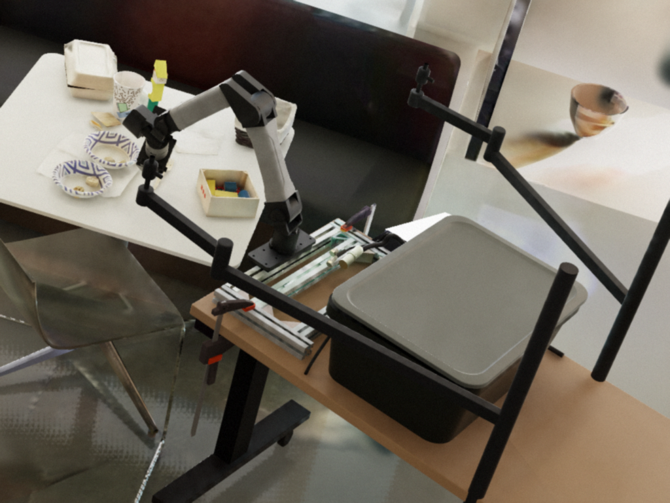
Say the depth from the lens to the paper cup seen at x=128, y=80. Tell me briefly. Roughly 13.3 feet.
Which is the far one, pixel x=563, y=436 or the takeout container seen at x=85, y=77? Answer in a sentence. The takeout container seen at x=85, y=77 is the more distant one.
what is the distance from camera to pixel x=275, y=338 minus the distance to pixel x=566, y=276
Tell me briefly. 2.0 feet, approximately.
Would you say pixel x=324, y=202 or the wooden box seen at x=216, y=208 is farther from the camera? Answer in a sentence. Pixel x=324, y=202 is the more distant one.
